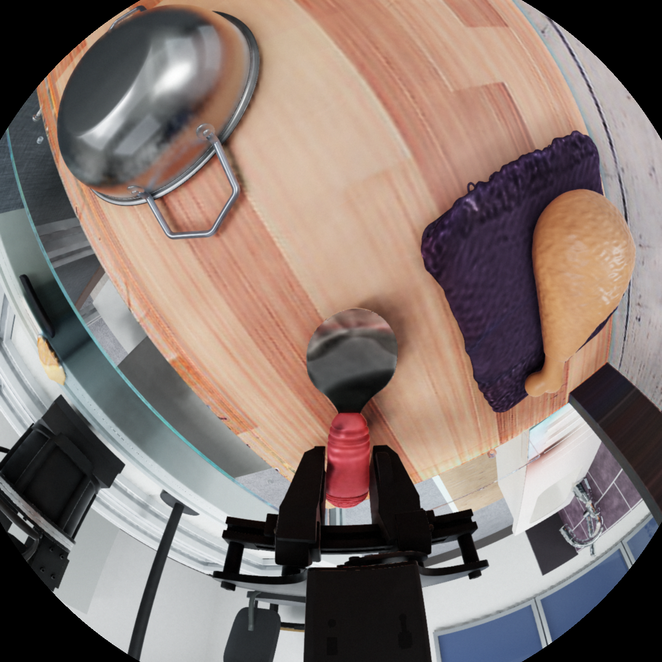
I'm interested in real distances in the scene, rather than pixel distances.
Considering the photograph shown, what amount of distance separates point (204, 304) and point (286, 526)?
0.09 m

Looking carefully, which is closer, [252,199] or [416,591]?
[416,591]

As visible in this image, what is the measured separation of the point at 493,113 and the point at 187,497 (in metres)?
0.34

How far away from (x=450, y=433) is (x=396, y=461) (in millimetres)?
53

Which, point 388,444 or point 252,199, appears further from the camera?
point 388,444

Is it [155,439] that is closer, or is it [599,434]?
[599,434]

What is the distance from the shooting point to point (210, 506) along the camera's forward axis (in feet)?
0.63

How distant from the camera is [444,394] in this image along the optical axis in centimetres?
12.4

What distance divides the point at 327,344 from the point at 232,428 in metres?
0.09

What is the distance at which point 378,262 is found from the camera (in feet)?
0.31

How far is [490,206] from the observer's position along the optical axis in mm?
74

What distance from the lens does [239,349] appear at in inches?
4.39

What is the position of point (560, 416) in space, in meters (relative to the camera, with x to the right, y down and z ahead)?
(0.175, 0.065, 0.139)

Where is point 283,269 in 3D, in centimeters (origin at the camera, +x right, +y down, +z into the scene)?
(-1.8, -2.3, 9.6)

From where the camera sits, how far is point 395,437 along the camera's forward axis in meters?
0.14

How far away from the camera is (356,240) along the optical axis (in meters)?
0.09

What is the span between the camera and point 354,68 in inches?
2.42
